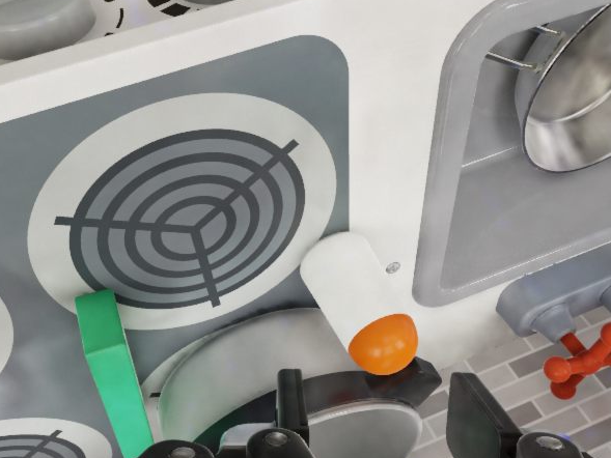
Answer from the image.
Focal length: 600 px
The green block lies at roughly 22.5 centimetres from the camera.
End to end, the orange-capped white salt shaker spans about 6.2 centimetres.
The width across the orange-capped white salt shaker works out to 3.0 centimetres.
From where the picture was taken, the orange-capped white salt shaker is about 23.7 centimetres away.
